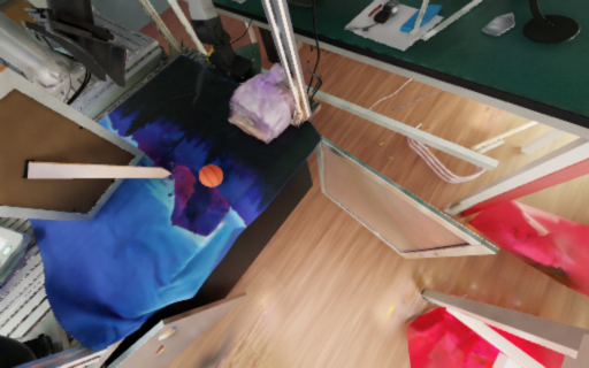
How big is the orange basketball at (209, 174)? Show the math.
Physical span: about 5.9 cm
Opposite edges: (202, 167), (219, 183)
Span in the image = sqrt((219 - 202)^2 + (183 - 167)^2) = 23 px
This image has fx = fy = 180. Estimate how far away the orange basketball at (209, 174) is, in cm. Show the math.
Distance = focal length * physical span / span in the image = 180 * 5.9 / 23 = 46.2 cm
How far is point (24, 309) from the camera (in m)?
0.49
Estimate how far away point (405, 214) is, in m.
0.59
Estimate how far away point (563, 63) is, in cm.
49.3
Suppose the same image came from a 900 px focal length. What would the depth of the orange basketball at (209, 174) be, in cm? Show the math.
Distance = focal length * physical span / span in the image = 900 * 5.9 / 23 = 230.9 cm
